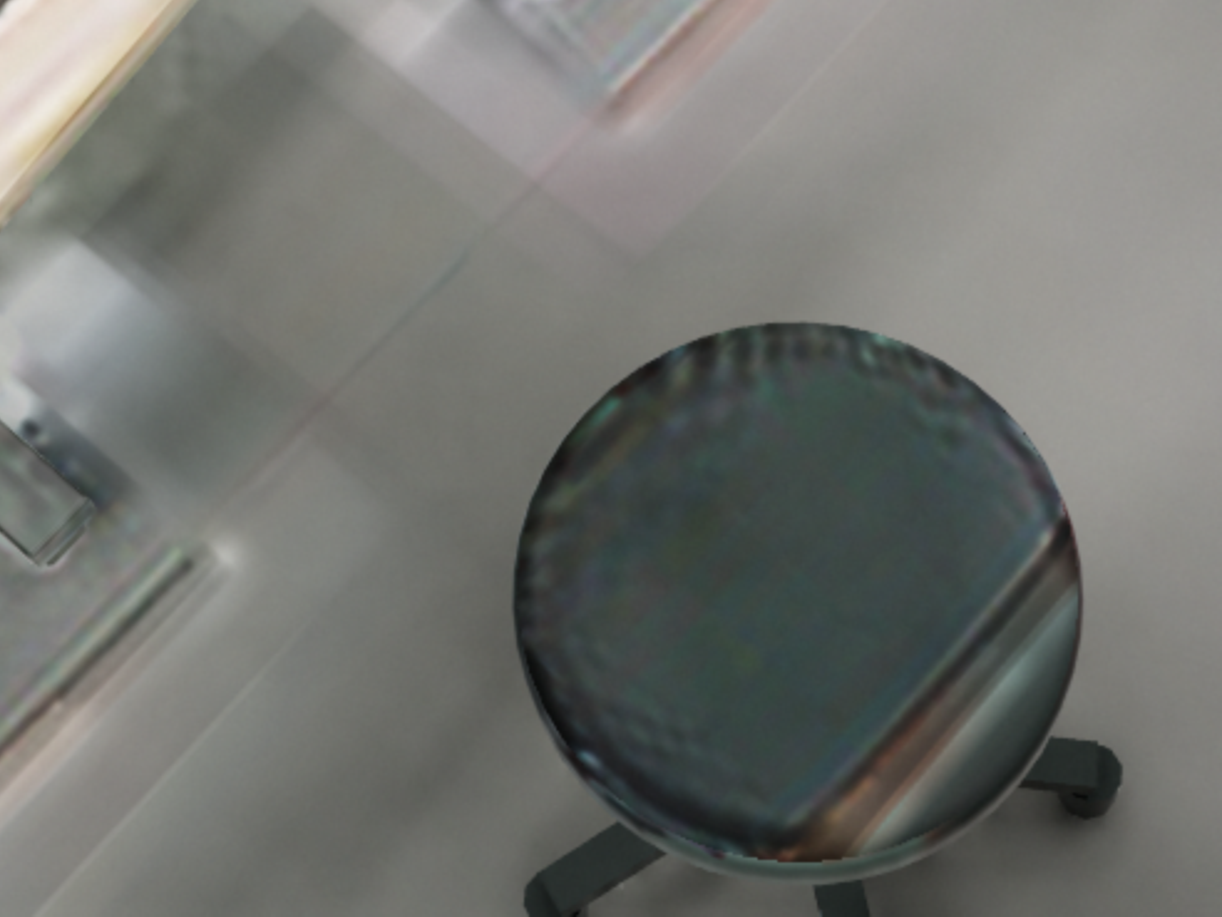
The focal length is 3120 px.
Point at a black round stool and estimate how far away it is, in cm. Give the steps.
Pixel: (830, 503)
Edge pixels: (514, 632), (1082, 608)
Apparent size = √((1082 − 514)² + (632 − 608)²) = 569 px
Actual size ≈ 31.0 cm
Distance from the camera = focal length × actual size / apparent size = 3120 × 31.0 / 569 = 170.0 cm
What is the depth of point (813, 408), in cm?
175.2
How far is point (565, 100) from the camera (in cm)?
232.4
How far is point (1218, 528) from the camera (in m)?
2.151
